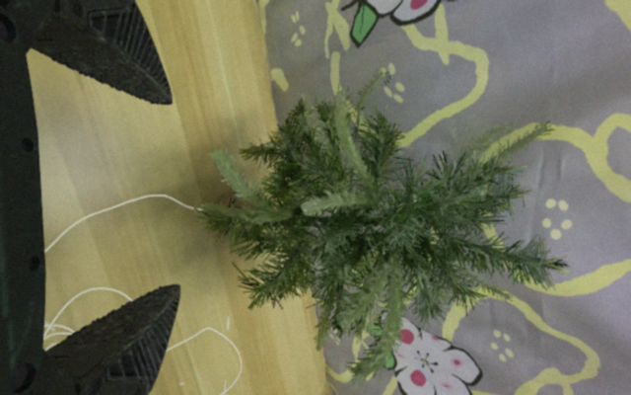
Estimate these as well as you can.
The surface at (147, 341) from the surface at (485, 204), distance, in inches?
11.3 in.
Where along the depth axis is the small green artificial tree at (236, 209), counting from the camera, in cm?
27.5 cm.
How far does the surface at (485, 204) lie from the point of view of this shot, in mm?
299 mm.
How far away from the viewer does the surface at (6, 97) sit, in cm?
6.2 cm.
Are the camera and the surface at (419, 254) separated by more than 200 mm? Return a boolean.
True
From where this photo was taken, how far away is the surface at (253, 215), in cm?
27.6 cm.
